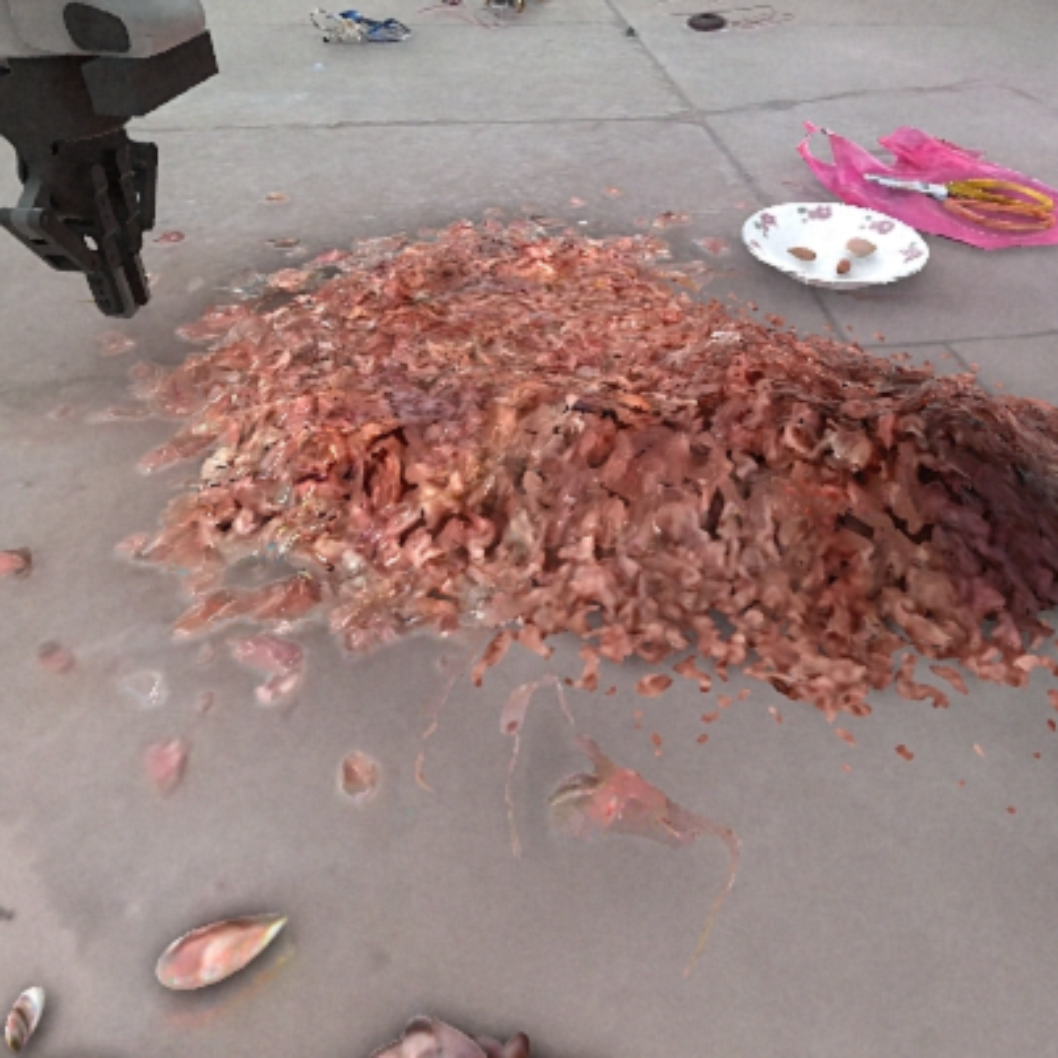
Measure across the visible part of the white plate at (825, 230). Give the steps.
Physical size ≈ 15.2 cm
Opposite edges: (747, 246), (925, 246)
Apparent size = 925 − 747 = 178 px
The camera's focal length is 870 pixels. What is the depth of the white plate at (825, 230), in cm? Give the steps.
Distance from the camera = focal length × physical size / apparent size = 870 × 15.2 / 178 = 74.3 cm
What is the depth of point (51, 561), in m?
0.438
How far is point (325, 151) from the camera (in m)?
0.919
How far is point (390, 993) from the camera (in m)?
0.290
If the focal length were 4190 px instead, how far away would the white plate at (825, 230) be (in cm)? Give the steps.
Distance from the camera = focal length × physical size / apparent size = 4190 × 15.2 / 178 = 357.8 cm
